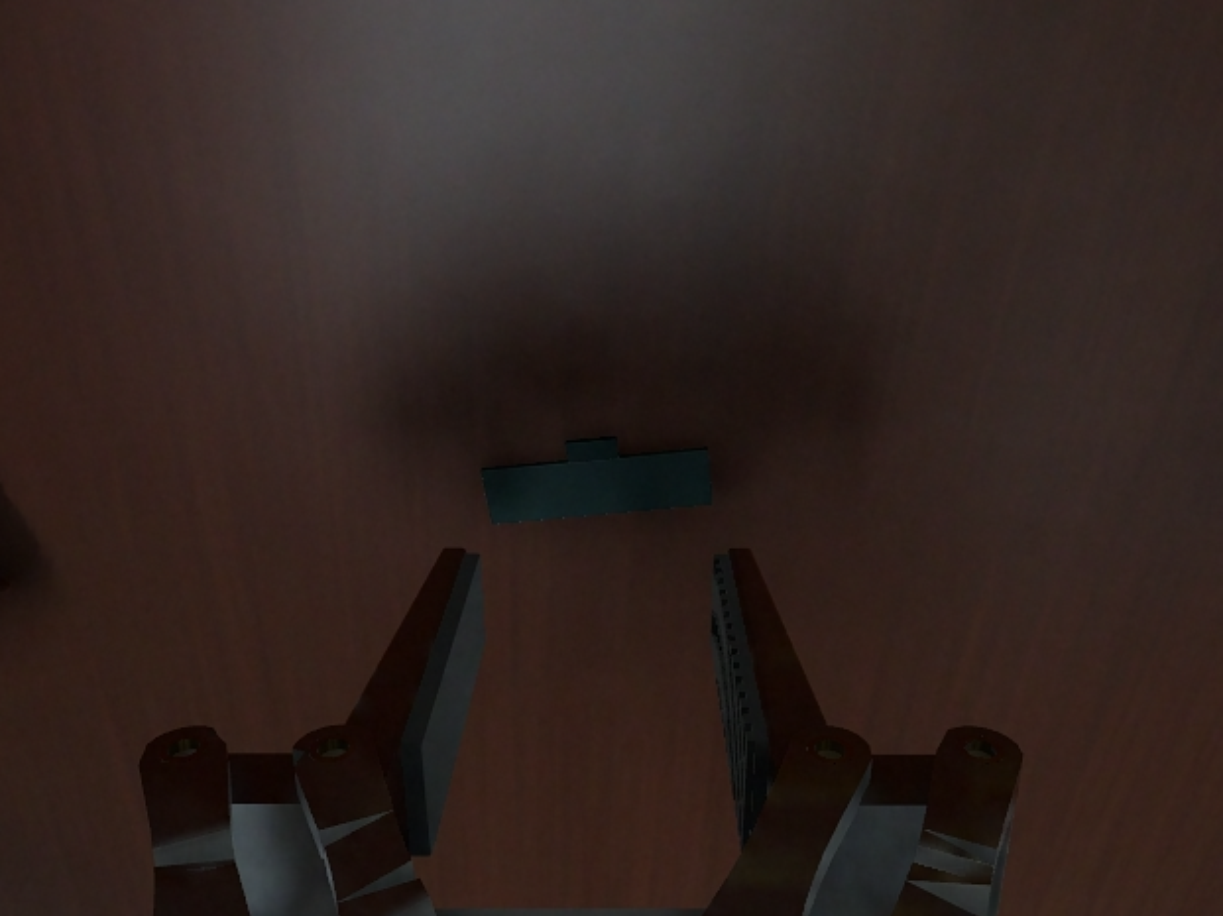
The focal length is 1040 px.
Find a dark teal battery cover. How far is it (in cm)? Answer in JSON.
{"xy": [561, 488], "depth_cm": 24.6}
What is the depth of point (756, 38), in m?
0.20
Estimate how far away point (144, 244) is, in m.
0.22
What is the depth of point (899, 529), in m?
0.26
